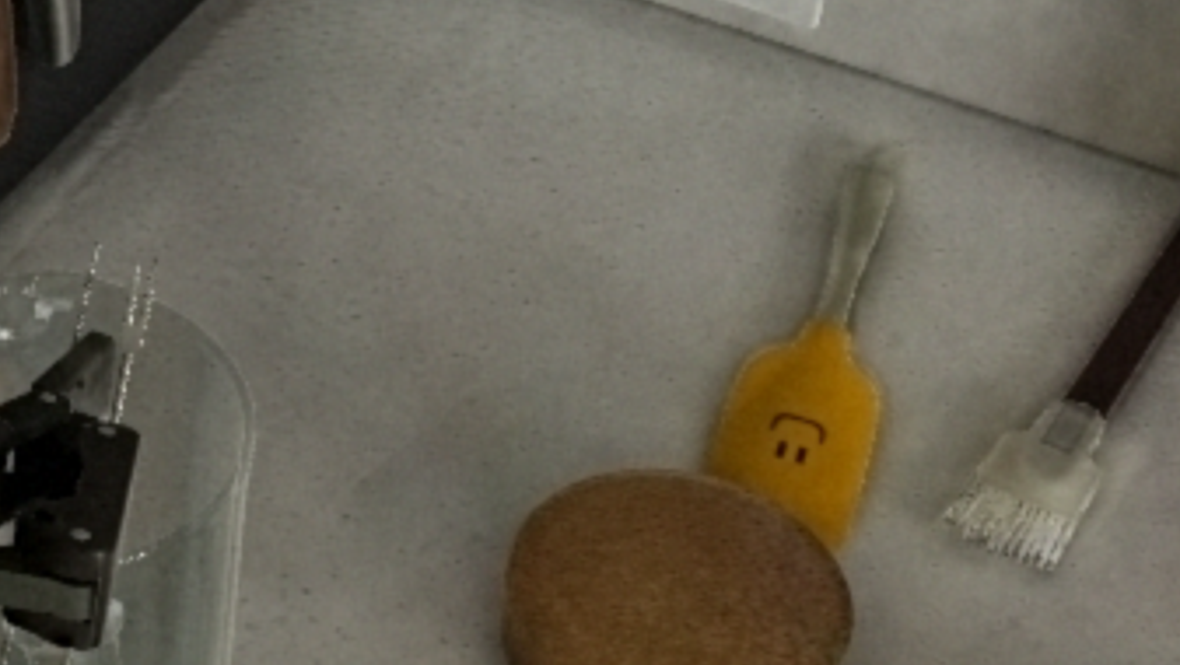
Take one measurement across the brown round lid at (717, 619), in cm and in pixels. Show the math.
Actual span ≈ 11.7 cm
Endpoints: (500, 619), (854, 619)
Span in the image = 854 − 500 = 354 px
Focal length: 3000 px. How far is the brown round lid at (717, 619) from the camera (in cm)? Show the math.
Depth = focal length × actual span ÷ span in the image = 3000 × 11.7 ÷ 354 = 99.2 cm
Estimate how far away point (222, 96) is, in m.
1.246
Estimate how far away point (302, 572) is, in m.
1.030
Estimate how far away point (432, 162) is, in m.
1.219
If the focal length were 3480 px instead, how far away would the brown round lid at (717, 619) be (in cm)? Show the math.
Depth = focal length × actual span ÷ span in the image = 3480 × 11.7 ÷ 354 = 115.0 cm
